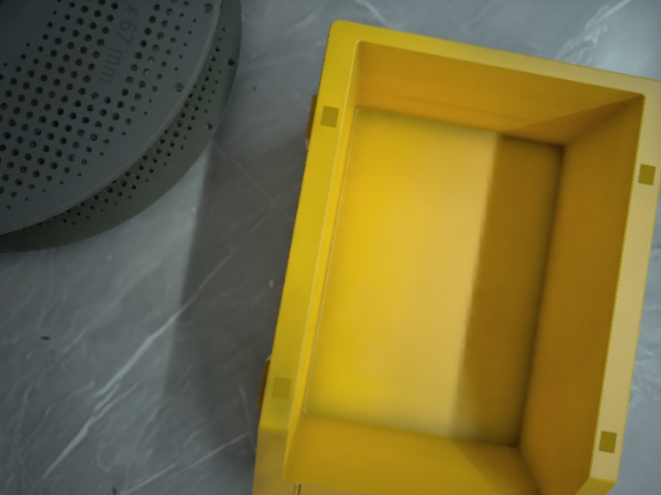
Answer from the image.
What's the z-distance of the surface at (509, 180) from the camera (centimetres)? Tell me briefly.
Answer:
The depth of the surface at (509, 180) is 33 centimetres.
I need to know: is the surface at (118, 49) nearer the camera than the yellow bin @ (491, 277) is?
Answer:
Yes
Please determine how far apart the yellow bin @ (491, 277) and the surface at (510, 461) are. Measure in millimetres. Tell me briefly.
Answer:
The 3D distance between the yellow bin @ (491, 277) and the surface at (510, 461) comes to 78 millimetres.
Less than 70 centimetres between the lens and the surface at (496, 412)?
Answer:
Yes
